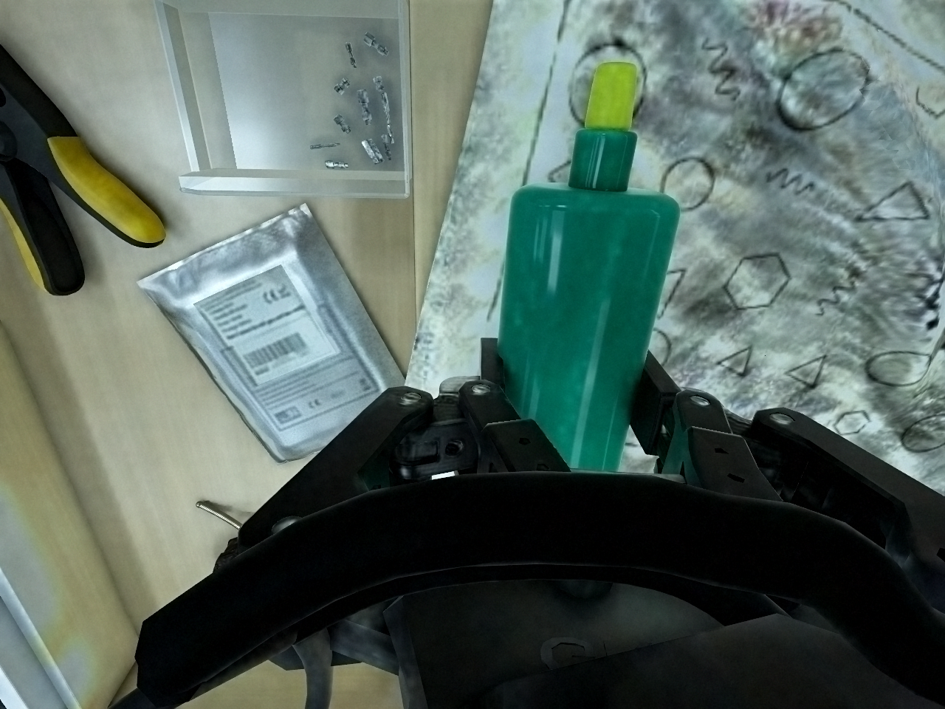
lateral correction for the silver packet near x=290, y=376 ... Left: 17.9 centimeters
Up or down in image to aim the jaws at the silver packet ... Down
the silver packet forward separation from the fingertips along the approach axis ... 17.2 centimeters
